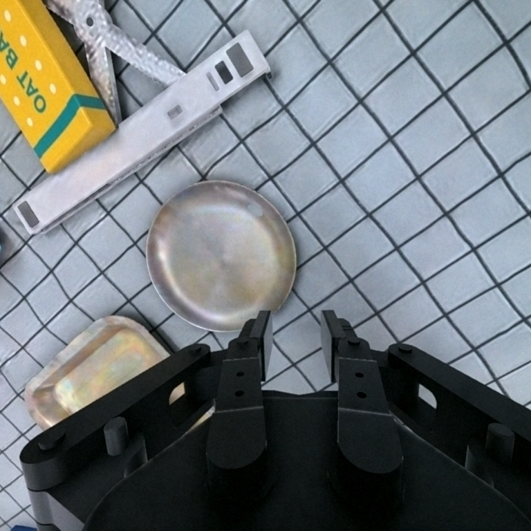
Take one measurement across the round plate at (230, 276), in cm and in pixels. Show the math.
True size ≈ 13.9 cm
Edges: (154, 288), (286, 222)
Apparent size = √((286 - 154)² + (288 - 222)²) = 148 px
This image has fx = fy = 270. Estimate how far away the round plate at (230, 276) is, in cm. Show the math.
Depth = focal length · true size / apparent size = 270 · 13.9 / 148 = 25.4 cm
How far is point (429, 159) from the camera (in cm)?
21.1
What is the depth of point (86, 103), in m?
0.201
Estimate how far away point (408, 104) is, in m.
0.205
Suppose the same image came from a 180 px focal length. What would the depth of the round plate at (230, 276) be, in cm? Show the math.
Depth = focal length · true size / apparent size = 180 · 13.9 / 148 = 16.9 cm
